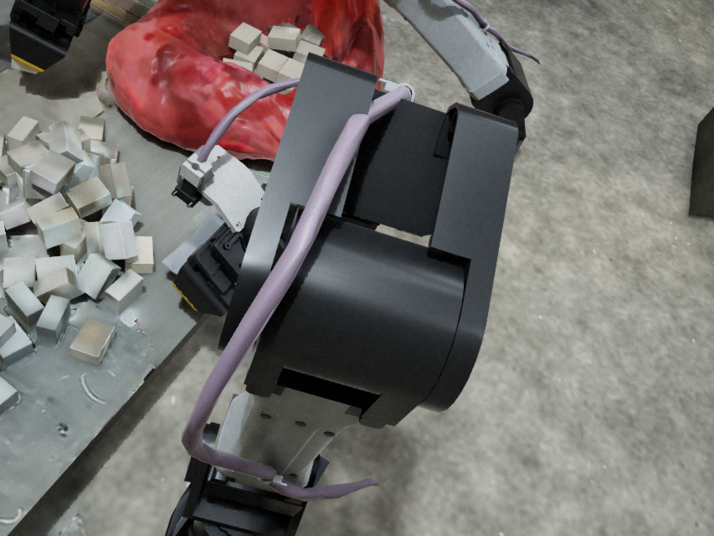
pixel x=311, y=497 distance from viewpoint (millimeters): 437
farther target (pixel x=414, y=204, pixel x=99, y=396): pixel x=99, y=396
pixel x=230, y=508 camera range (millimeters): 499
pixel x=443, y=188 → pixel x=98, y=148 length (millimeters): 601
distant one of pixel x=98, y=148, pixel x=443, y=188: pixel x=98, y=148
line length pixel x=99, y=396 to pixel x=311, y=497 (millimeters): 267
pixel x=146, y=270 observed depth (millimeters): 695
